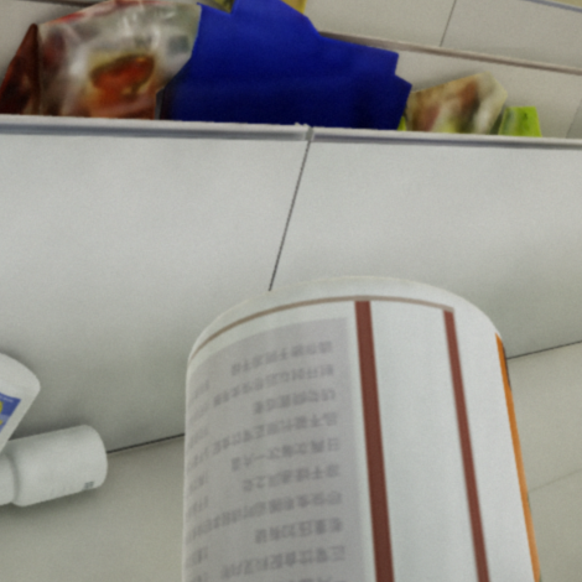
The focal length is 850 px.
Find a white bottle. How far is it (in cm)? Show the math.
Pixel: (73, 472)
Edge pixels: (12, 474), (106, 454)
Size in the image = sqrt((106 - 12)^2 + (474 - 454)^2) = 96 px
Physical size: about 6.9 cm
Distance from the camera = focal length * physical size / size in the image = 850 * 6.9 / 96 = 61.1 cm
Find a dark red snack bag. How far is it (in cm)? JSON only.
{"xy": [24, 88], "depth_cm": 82.9}
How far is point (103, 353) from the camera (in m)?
0.65
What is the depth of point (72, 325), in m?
0.62
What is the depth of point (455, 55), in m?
1.22
